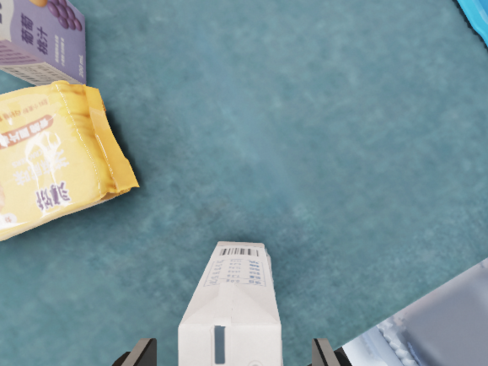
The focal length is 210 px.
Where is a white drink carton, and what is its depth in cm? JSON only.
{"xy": [241, 291], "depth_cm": 9.9}
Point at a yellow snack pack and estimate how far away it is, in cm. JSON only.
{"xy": [2, 161], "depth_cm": 14.0}
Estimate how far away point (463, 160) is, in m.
0.191
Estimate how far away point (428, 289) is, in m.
0.189
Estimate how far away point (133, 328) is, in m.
0.186
